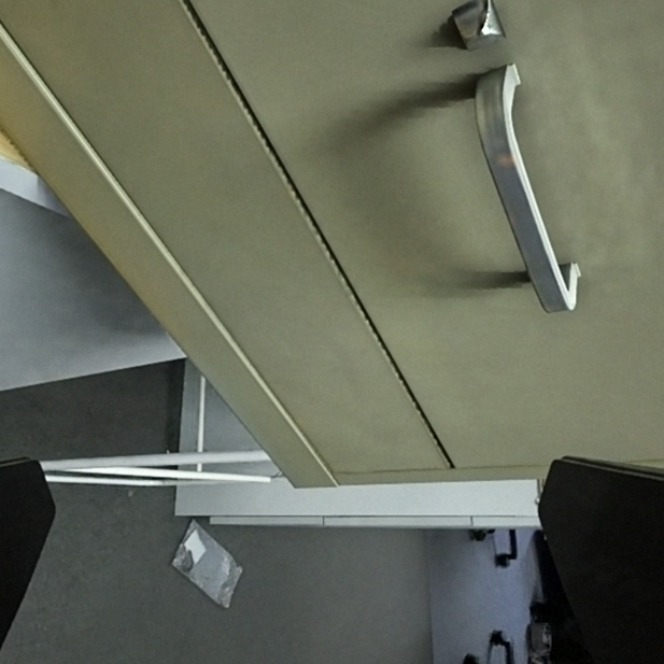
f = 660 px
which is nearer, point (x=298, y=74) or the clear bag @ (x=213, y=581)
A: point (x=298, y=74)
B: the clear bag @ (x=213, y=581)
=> A
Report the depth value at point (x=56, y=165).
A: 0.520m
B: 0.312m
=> B
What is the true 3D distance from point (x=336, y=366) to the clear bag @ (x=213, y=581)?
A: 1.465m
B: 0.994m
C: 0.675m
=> A
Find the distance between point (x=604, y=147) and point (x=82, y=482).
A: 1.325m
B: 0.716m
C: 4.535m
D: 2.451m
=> A
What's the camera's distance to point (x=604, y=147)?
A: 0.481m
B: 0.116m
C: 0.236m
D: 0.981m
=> C
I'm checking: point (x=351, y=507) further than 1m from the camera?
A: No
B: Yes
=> B
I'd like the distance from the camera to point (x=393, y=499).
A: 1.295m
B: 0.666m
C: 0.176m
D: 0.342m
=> A
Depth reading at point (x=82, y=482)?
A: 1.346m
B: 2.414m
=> A
